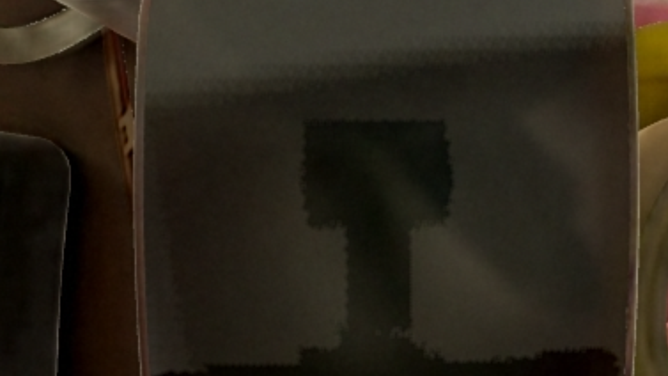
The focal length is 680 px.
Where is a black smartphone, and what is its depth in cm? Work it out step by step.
Pixel: (318, 268)
Opposite edges: (138, 325), (636, 325)
Size in pixels = 636 - 138 = 498 px
Real size ≈ 7.5 cm
Distance from the camera = focal length * real size / size in pixels = 680 * 7.5 / 498 = 10.2 cm
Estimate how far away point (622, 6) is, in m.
0.10
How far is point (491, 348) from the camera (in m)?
0.10
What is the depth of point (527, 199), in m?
0.10
